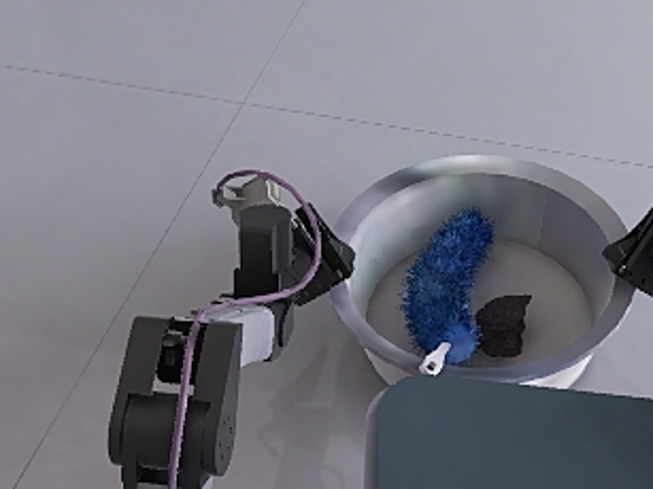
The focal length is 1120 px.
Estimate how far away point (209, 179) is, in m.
1.674
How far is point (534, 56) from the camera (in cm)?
186.8
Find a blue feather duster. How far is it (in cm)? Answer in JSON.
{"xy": [454, 332], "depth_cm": 129.2}
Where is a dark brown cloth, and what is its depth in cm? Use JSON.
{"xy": [496, 339], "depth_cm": 138.4}
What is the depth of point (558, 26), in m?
1.930
